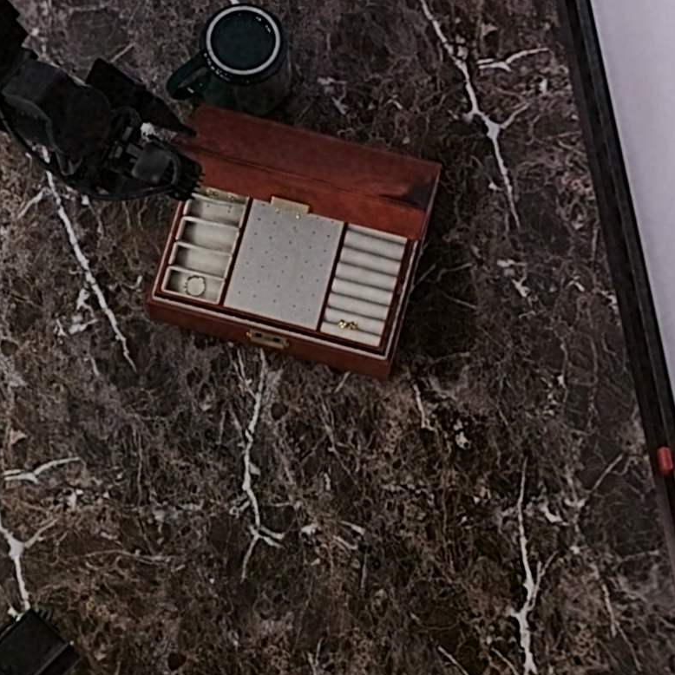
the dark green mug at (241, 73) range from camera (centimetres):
202
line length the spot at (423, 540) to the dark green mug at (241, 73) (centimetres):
46
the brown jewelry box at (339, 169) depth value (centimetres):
191
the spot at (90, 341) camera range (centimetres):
204
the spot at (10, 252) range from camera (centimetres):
206
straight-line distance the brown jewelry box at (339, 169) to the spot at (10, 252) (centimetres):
35
